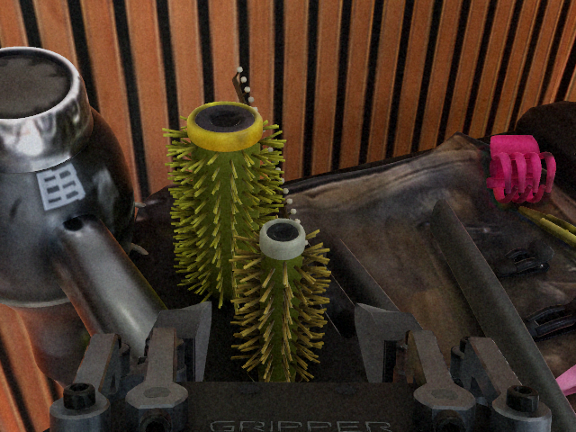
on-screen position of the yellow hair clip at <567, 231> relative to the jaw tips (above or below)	above
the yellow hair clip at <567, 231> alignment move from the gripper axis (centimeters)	right 18.5, down 1.1
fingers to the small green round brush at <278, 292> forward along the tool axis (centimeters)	3.3
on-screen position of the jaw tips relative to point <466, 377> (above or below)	above
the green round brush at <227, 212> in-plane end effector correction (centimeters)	left 2.3, up 2.1
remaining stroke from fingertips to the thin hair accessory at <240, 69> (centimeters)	14.0
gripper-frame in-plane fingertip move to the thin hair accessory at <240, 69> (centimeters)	left 1.8, up 8.6
